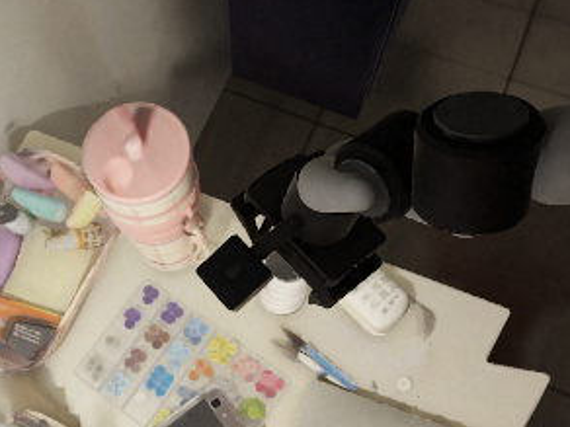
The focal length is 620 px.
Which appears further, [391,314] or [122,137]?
[391,314]

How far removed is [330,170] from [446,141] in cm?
9.5

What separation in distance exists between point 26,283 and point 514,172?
513mm

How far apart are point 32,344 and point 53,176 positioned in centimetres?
18.9

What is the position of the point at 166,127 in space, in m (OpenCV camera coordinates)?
(-0.094, -0.068, 0.488)

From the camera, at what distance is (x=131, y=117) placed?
0.489 m

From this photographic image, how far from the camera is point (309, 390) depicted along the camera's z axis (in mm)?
616

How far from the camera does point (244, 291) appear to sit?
43.4 centimetres

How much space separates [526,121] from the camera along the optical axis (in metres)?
0.329

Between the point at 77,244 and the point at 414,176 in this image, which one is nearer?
the point at 414,176

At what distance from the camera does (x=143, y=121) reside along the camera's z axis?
48.9 centimetres

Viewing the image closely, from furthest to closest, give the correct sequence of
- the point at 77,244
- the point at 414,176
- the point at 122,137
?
the point at 77,244
the point at 122,137
the point at 414,176

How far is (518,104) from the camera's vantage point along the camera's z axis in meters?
0.341

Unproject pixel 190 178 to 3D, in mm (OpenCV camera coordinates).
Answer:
(-77, -28, 498)

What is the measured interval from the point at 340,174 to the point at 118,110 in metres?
0.202

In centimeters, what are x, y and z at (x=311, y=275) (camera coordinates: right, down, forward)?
(2.0, 4.9, 48.6)

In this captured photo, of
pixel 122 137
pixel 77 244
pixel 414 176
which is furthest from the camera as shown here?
pixel 77 244

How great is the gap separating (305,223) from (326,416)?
0.246 meters

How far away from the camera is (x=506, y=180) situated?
1.076ft

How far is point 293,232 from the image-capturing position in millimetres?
457

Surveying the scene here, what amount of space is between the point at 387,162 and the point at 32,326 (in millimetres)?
422

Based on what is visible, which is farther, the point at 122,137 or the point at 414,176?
the point at 122,137

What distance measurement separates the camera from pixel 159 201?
47.6cm
